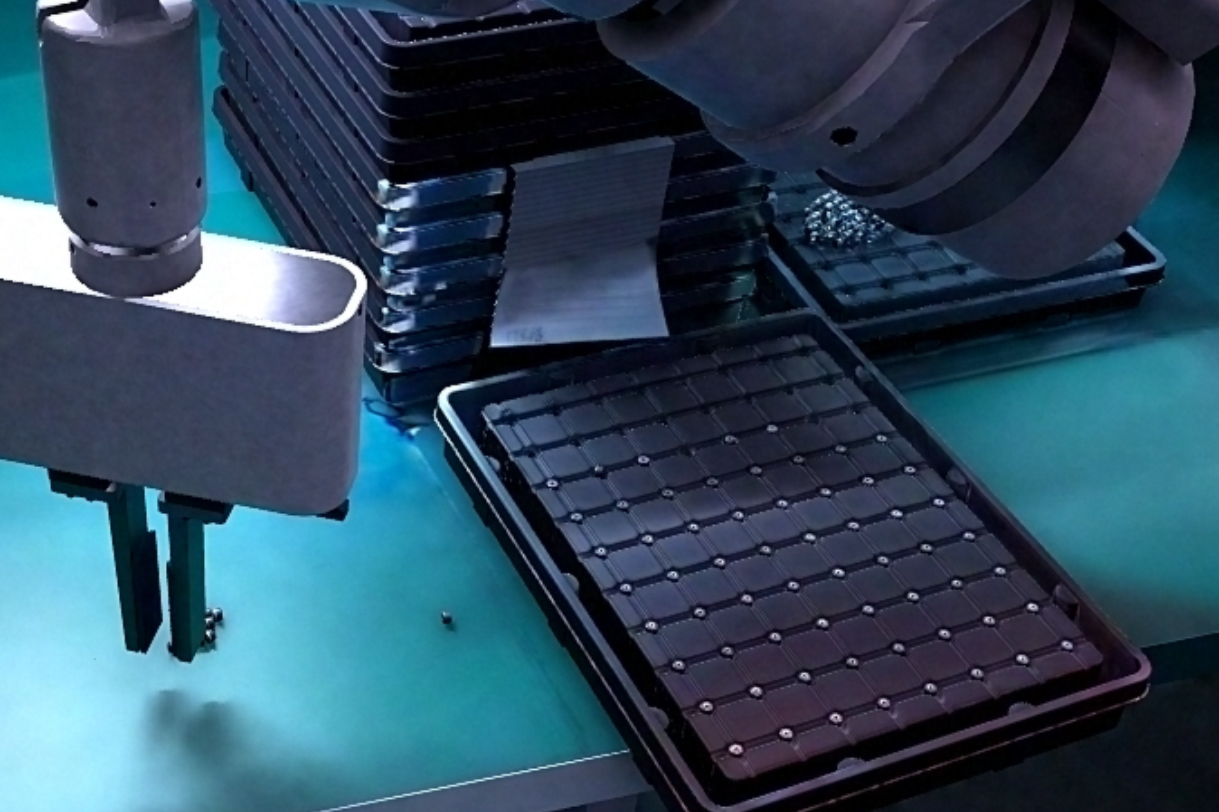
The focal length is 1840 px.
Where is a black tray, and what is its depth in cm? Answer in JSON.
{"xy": [516, 418], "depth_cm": 88.8}
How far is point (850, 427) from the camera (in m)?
0.898
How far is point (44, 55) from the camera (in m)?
0.583
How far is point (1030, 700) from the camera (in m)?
0.781
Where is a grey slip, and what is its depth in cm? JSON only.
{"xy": [556, 268], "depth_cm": 91.4}
